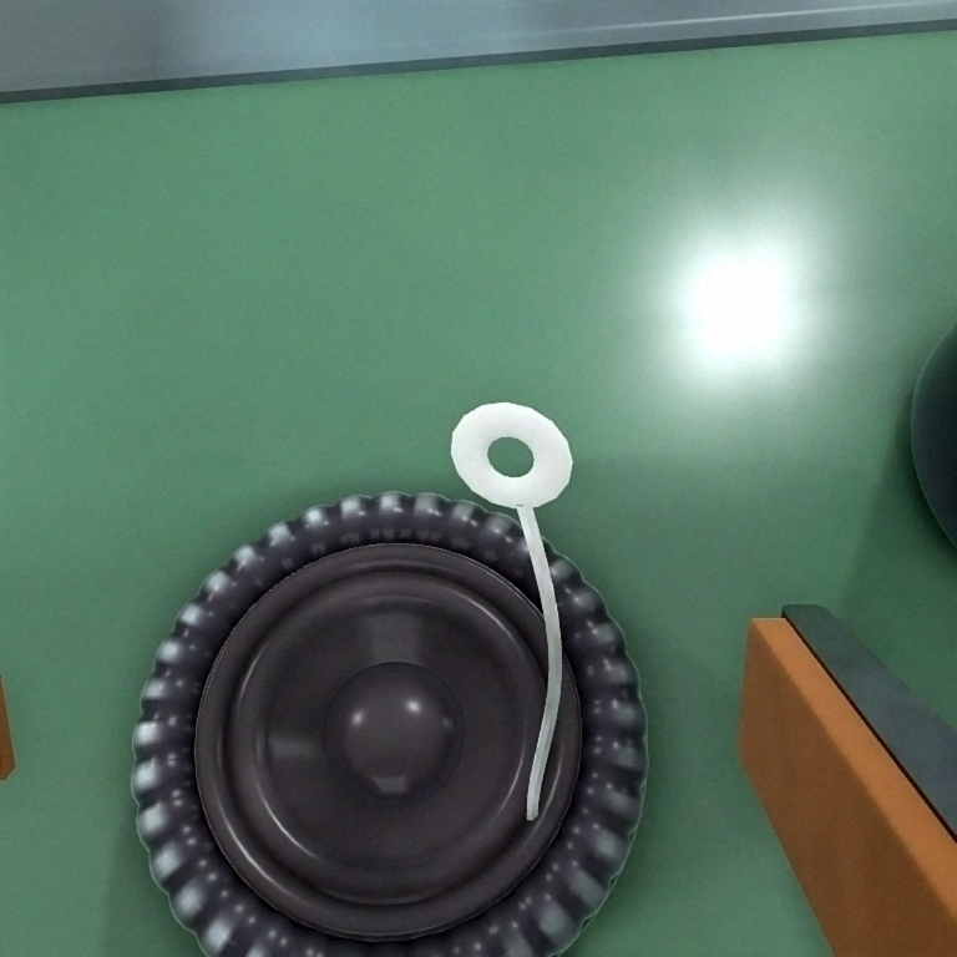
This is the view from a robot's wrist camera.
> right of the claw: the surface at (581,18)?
yes
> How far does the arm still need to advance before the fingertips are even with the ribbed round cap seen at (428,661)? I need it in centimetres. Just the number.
3
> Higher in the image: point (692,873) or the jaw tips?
the jaw tips
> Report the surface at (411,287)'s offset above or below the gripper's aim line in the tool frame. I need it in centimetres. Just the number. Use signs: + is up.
3
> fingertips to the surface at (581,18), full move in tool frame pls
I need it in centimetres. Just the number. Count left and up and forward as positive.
[-3, 8, 12]
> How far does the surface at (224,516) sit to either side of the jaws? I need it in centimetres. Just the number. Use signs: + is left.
3
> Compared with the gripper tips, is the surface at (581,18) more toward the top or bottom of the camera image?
top
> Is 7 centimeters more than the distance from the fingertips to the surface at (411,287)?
no
